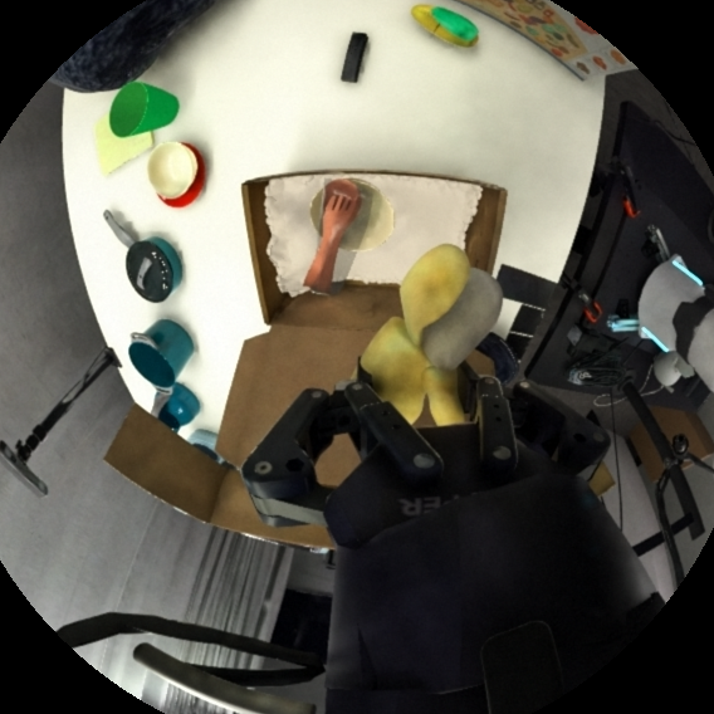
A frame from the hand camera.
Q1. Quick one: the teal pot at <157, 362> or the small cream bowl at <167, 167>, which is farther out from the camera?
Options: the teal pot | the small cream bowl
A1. the teal pot

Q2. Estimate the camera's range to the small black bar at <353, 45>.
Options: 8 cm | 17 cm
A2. 17 cm

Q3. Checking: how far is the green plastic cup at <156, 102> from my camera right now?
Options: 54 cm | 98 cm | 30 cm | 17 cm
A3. 17 cm

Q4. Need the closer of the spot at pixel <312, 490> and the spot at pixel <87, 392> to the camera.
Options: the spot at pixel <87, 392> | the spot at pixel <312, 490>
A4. the spot at pixel <312, 490>

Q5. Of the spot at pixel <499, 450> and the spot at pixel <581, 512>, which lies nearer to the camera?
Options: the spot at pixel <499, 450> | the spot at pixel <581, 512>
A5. the spot at pixel <581, 512>

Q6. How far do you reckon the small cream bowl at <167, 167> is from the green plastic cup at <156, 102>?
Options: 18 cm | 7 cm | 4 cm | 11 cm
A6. 11 cm

